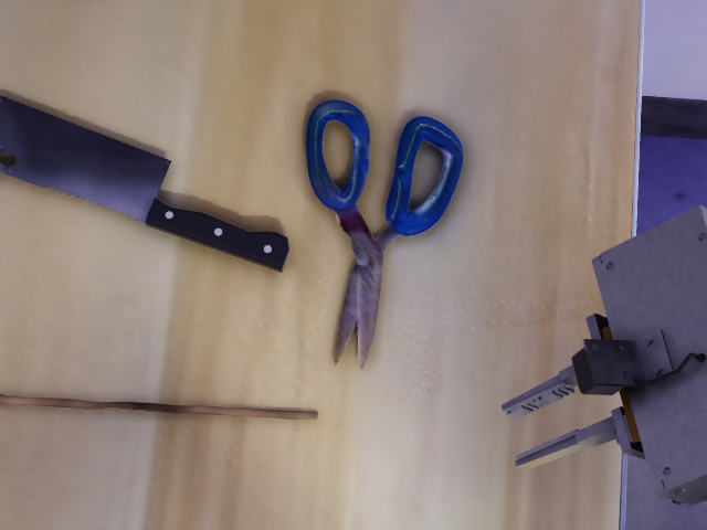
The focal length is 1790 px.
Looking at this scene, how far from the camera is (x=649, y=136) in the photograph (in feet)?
6.686

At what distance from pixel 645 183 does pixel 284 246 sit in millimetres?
880

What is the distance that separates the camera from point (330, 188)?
124.8 centimetres

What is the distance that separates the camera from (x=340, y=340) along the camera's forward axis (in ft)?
4.003

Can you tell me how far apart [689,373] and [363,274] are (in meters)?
0.319

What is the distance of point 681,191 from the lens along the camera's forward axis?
201.9 cm

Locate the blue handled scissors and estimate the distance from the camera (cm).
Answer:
(354, 304), 122.8 cm

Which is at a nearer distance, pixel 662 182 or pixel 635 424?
pixel 635 424

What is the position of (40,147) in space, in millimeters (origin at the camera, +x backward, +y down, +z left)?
(-1250, -82, 219)

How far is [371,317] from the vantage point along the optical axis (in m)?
1.224

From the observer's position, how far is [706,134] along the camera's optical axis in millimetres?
2023

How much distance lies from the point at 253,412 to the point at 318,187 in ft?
0.543

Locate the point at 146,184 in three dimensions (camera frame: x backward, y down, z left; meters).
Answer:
(-1.245, -0.056, 0.144)

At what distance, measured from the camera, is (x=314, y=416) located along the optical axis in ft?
3.949

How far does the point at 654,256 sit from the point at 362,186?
300 mm

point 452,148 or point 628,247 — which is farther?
point 452,148

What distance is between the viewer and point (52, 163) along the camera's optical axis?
4.090 ft

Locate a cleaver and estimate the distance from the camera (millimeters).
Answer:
(67, 157), 1249 millimeters

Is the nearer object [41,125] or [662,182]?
[41,125]
